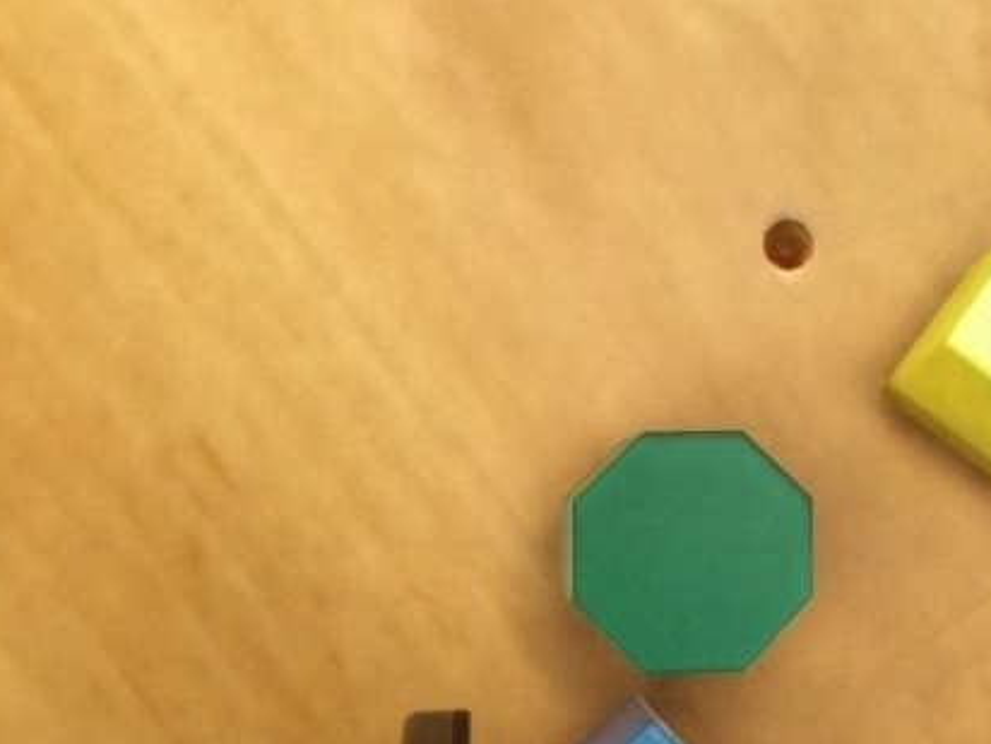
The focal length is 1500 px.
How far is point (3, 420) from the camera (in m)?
0.267
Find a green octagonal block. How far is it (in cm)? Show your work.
Pixel: (703, 530)
Opposite edges: (561, 552), (812, 552)
Size in pixels = 812 - 561 = 251 px
True size ≈ 4.0 cm
Depth = focal length × true size / size in pixels = 1500 × 4.0 / 251 = 23.9 cm
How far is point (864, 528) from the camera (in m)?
0.272
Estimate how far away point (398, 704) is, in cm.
26.7
